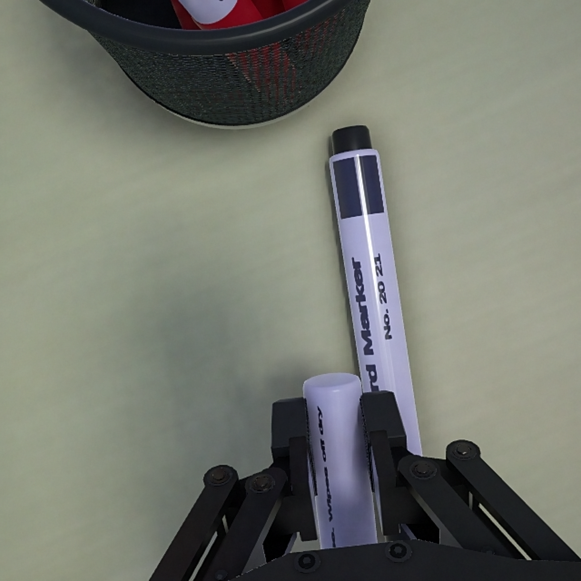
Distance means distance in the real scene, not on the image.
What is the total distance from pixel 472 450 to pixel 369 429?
2.4 centimetres

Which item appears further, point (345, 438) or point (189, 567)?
point (345, 438)

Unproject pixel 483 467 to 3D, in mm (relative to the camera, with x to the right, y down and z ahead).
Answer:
(40, 37, 145)

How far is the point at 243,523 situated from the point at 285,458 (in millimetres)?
22

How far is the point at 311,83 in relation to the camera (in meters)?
0.196

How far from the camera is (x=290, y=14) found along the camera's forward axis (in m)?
0.125

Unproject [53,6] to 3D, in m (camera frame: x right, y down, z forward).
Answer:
(-0.043, -0.051, 0.125)

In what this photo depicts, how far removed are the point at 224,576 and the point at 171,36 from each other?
0.099m

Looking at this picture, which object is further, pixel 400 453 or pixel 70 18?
pixel 400 453

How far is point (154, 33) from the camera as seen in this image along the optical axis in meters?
0.125

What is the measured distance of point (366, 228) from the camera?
213 mm

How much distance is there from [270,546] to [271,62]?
0.106m

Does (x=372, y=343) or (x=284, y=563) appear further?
(x=372, y=343)

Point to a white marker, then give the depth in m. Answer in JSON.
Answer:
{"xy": [363, 241], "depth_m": 0.213}

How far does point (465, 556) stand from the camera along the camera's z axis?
0.402 feet

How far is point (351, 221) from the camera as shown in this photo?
214mm

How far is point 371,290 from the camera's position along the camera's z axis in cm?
21.4

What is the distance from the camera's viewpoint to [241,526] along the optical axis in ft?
0.454

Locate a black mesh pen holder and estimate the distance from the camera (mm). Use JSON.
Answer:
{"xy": [142, 28], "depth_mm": 125}
